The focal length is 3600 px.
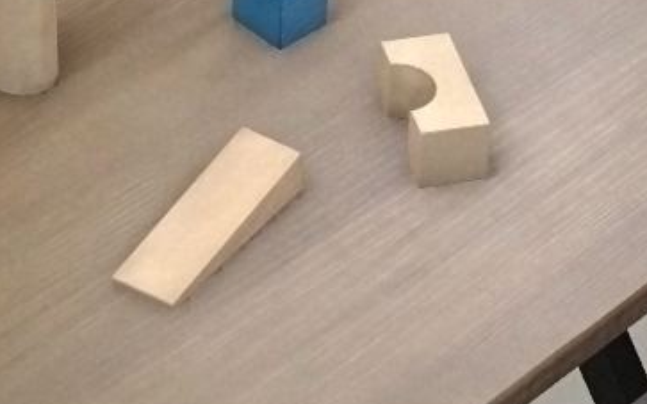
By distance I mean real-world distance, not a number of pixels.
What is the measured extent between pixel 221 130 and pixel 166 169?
33 millimetres

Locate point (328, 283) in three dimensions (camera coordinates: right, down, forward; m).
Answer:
(0.002, 0.032, 1.395)

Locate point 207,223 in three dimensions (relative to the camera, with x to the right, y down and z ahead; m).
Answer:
(-0.045, 0.008, 1.404)

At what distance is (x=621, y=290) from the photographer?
139.6cm

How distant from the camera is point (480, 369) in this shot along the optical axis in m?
1.36

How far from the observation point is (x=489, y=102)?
148.3cm

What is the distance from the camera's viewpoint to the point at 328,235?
1417 mm

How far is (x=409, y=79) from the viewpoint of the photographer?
1.46 m

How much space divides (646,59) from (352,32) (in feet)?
0.41

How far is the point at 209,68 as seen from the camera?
4.908 ft

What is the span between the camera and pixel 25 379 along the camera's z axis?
1.35m

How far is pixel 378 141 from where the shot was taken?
4.796 feet
